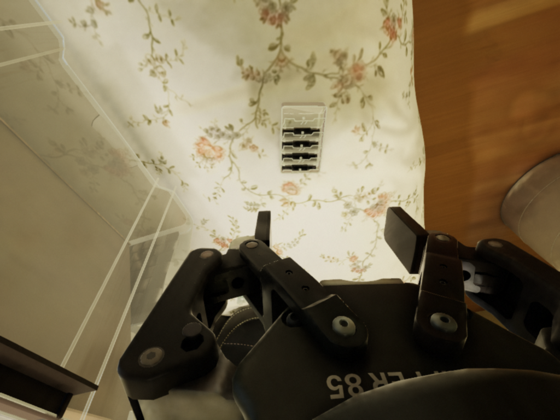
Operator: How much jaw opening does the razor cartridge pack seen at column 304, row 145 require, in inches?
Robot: around 1.8 in
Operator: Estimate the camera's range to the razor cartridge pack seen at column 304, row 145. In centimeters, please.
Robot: around 29.8 cm
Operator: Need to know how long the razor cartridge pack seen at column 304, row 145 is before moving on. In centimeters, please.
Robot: around 7.8 cm
